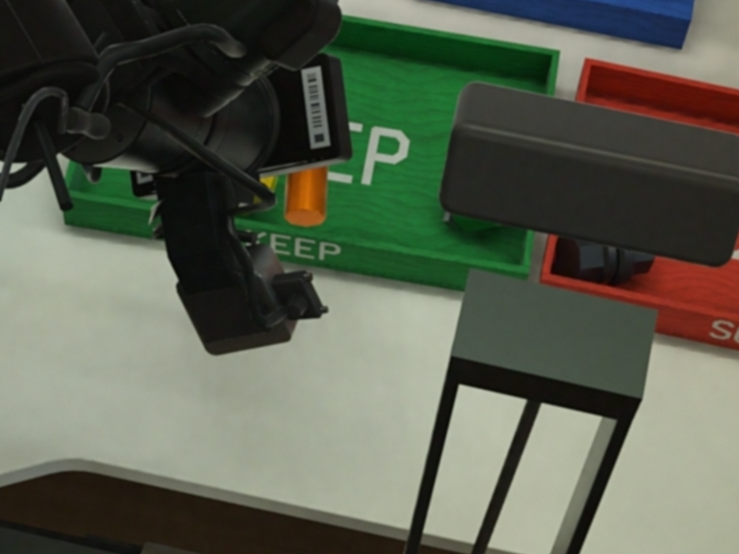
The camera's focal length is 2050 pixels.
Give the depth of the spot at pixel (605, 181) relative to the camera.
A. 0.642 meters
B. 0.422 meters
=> A.
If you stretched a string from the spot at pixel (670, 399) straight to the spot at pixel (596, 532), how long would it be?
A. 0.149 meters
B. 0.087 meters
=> B.
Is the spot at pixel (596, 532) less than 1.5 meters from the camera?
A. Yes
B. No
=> A.
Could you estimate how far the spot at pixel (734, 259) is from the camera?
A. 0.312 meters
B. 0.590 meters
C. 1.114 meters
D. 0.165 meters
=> C.
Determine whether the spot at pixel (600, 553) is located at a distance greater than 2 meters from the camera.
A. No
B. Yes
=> A.
